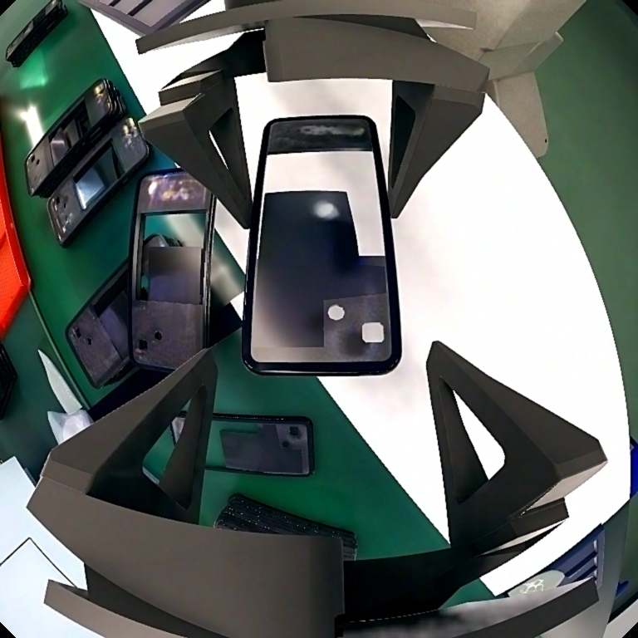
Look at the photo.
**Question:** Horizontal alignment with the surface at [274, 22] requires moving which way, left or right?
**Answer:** Left

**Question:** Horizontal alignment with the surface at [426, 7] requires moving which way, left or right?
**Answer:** Right

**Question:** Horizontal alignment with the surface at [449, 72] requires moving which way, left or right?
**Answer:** Right

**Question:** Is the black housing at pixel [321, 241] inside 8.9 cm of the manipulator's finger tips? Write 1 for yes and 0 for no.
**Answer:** 1

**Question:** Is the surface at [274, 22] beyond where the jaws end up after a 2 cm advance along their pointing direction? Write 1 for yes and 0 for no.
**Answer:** 0

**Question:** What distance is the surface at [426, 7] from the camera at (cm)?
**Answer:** 5 cm

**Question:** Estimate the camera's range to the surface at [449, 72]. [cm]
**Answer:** 7 cm

